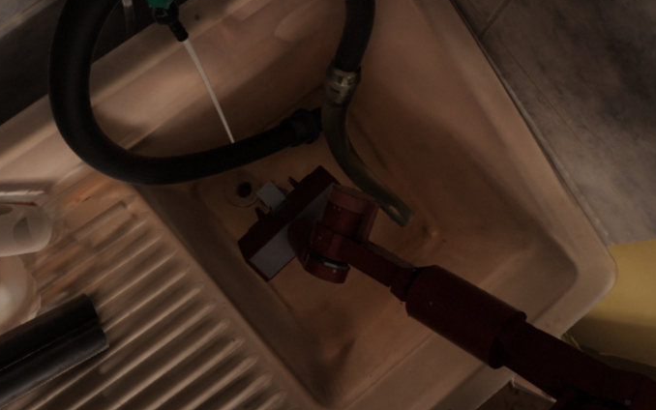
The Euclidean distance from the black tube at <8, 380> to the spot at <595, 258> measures 64.9 cm.
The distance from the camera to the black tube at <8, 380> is 73.6 cm.
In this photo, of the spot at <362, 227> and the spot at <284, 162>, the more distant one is the spot at <284, 162>.
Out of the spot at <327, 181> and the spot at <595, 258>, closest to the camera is the spot at <595, 258>.
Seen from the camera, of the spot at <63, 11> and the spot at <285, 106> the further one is the spot at <285, 106>.
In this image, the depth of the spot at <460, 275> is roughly 91.0 cm.
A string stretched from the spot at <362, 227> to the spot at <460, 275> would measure 19.8 cm.
